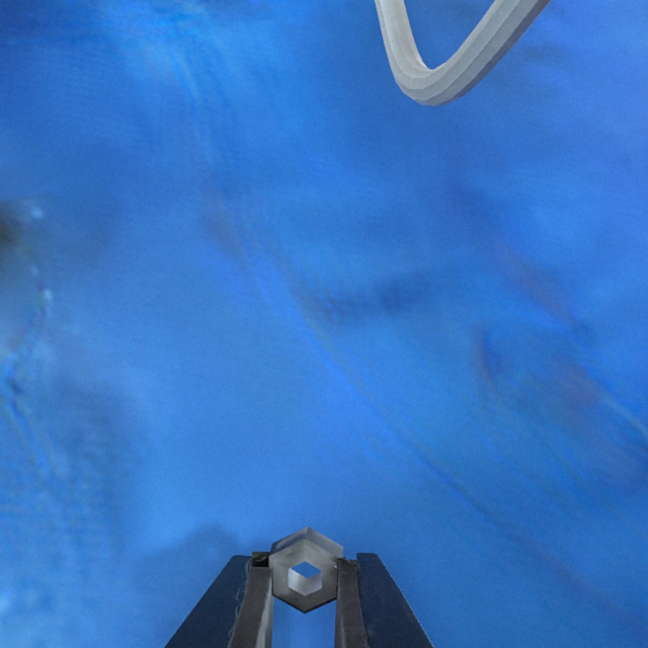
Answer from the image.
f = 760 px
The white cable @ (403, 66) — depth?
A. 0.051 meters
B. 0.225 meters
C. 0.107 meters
C
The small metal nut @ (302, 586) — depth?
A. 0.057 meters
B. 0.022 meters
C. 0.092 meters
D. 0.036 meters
C
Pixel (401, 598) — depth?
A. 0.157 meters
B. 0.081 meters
B
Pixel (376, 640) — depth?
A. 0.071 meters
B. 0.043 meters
A
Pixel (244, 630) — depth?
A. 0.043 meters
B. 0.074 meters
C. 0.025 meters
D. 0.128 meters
B
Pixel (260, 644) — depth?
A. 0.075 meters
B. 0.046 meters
A
